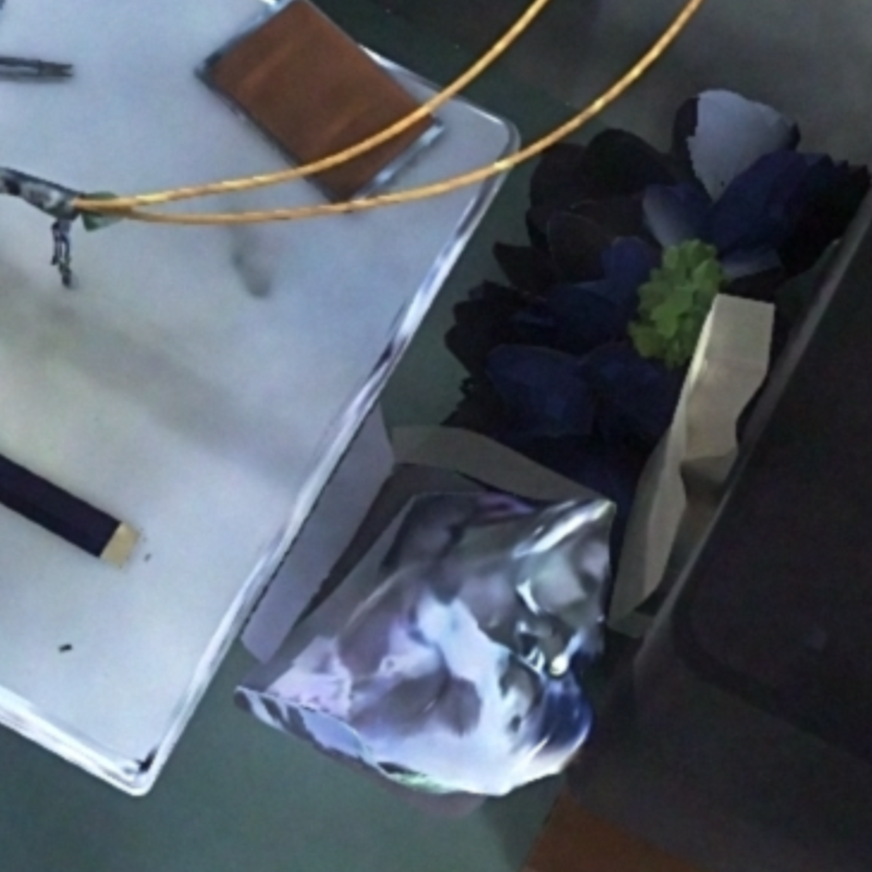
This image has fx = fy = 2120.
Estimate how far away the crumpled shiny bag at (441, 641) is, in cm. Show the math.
Real span ≈ 39.4 cm
Edges: (366, 778), (540, 465)
Span in the image = √((540 - 366)² + (778 - 465)²) = 358 px
Distance = focal length × real span / span in the image = 2120 × 39.4 / 358 = 233.3 cm
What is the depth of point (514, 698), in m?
2.23
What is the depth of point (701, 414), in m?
2.01
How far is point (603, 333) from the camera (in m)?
2.50
